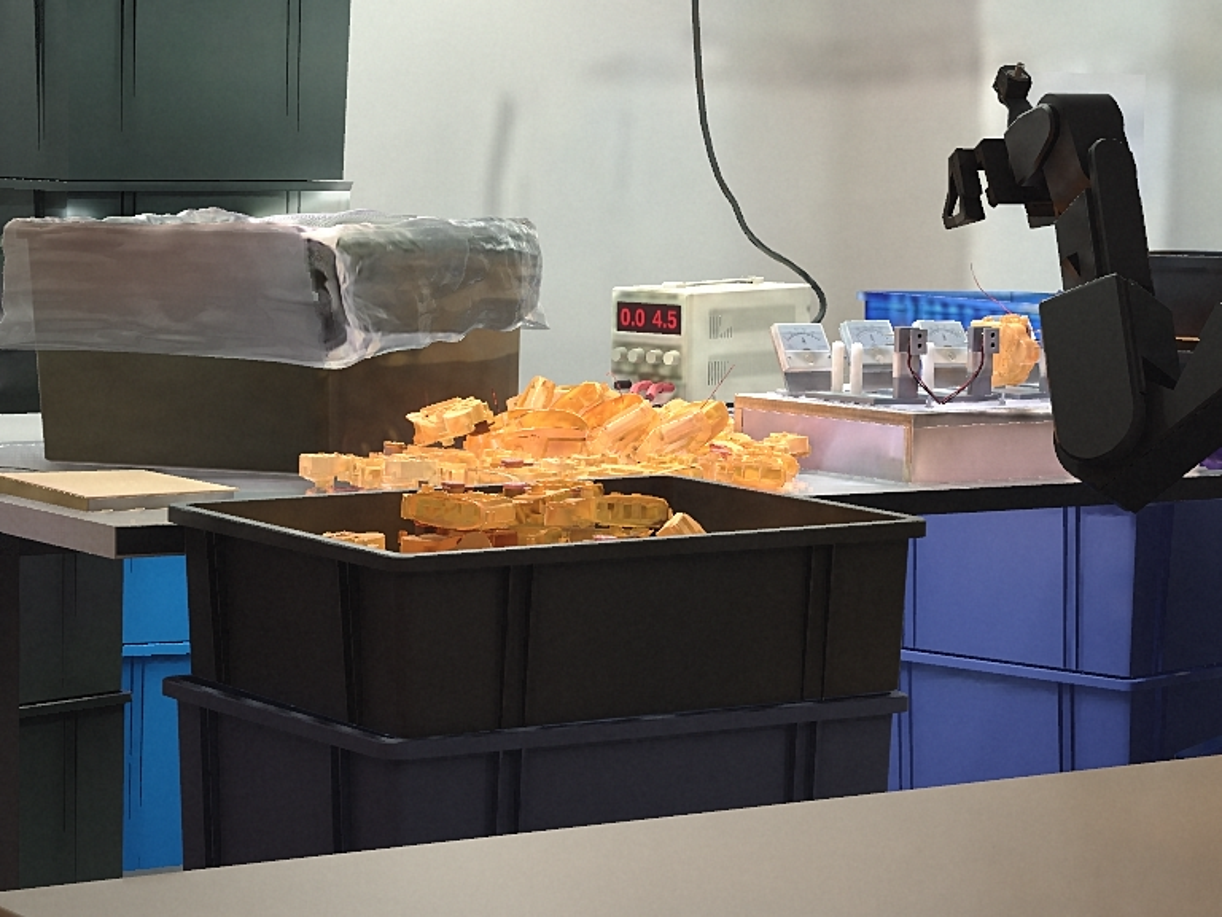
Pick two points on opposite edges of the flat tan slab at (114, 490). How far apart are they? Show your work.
Physical span ≈ 22.0 cm
Opposite edges: (6, 493), (235, 487)
Span in the image = √((235 − 6)² + (493 − 487)²) = 229 px
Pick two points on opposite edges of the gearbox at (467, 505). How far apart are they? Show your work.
Physical span ≈ 10.1 cm
Opposite edges: (402, 499), (515, 511)
Span in the image = √((515 − 402)² + (511 − 499)²) = 114 px
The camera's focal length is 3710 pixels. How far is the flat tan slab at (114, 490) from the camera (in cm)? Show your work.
Distance from the camera = focal length × physical span ÷ span in the image = 3710 × 22.0 ÷ 229 = 356.4 cm
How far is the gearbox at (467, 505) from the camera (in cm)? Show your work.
Distance from the camera = focal length × physical span ÷ span in the image = 3710 × 10.1 ÷ 114 = 328.7 cm
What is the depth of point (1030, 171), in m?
3.309
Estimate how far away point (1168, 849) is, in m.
1.903
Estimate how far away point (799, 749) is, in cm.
314.8
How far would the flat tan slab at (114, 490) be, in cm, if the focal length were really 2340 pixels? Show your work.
Distance from the camera = focal length × physical span ÷ span in the image = 2340 × 22.0 ÷ 229 = 224.8 cm
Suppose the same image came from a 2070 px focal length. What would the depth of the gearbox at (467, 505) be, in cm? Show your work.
Distance from the camera = focal length × physical span ÷ span in the image = 2070 × 10.1 ÷ 114 = 183.4 cm
